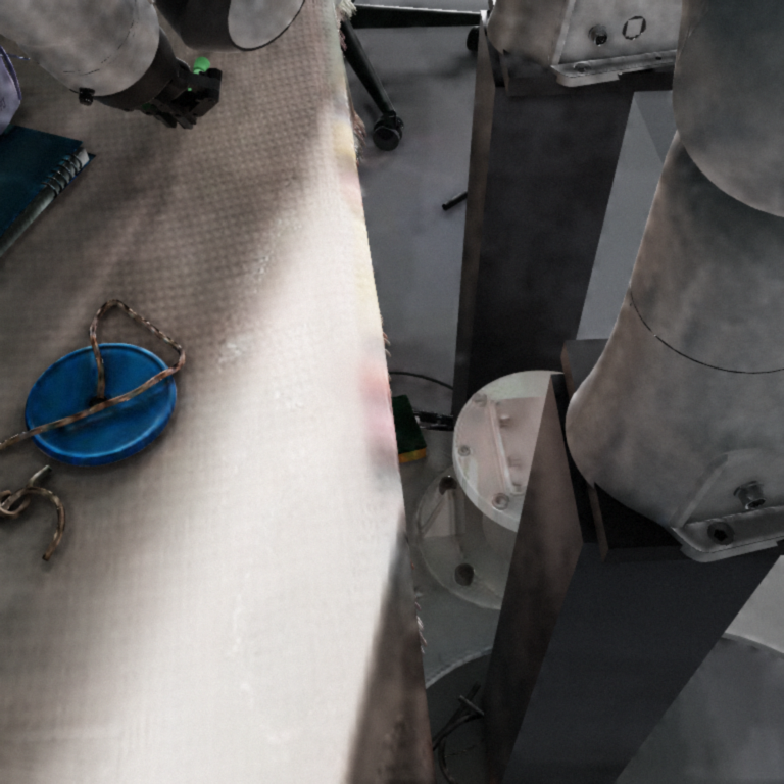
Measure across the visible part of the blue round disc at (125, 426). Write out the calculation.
Actual size ≈ 9.0 cm
Endpoints: (53, 458), (175, 404)
Apparent size = √((175 - 53)² + (458 - 404)²) = 133 px
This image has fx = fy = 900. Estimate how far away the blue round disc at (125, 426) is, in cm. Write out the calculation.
Distance from the camera = focal length × actual size / apparent size = 900 × 9.0 / 133 = 60.9 cm
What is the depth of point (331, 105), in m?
0.87
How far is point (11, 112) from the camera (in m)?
0.82
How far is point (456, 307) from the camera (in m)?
1.72
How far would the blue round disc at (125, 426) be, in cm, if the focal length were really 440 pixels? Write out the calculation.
Distance from the camera = focal length × actual size / apparent size = 440 × 9.0 / 133 = 29.8 cm
